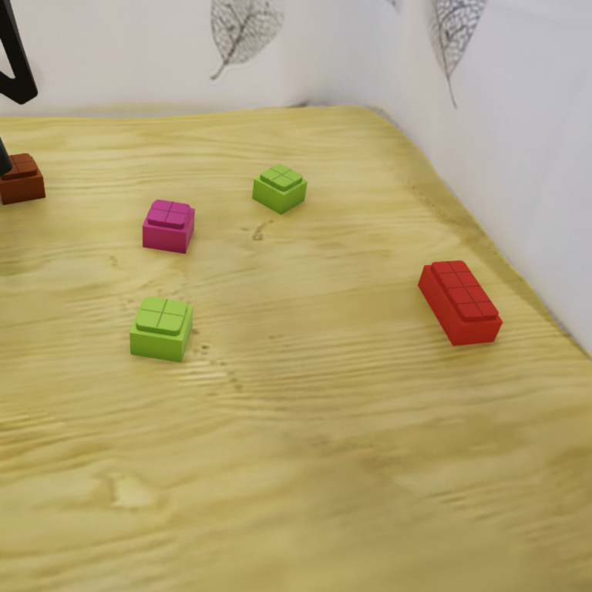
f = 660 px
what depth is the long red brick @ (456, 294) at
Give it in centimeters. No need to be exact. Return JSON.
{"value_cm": 46}
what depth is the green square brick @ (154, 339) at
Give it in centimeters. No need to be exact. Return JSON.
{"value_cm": 40}
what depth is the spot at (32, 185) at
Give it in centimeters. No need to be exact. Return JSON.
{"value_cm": 51}
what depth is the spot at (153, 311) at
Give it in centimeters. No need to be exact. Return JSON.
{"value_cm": 40}
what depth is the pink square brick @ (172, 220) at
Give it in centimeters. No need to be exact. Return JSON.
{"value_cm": 48}
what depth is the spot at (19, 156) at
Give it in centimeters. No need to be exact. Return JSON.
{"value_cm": 51}
